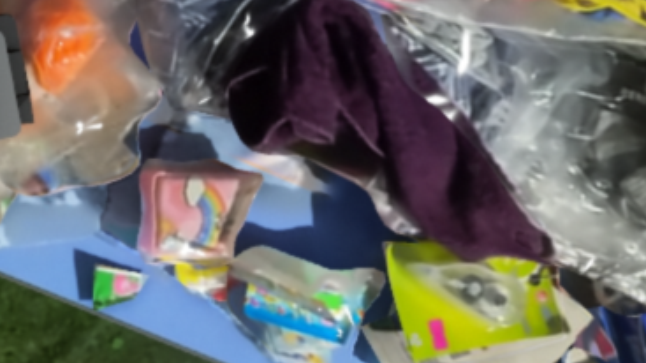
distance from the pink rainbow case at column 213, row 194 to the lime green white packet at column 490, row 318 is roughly 23.1 centimeters
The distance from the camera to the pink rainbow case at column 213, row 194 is 88.5 centimeters.
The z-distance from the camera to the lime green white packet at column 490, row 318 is 91.2 centimeters.
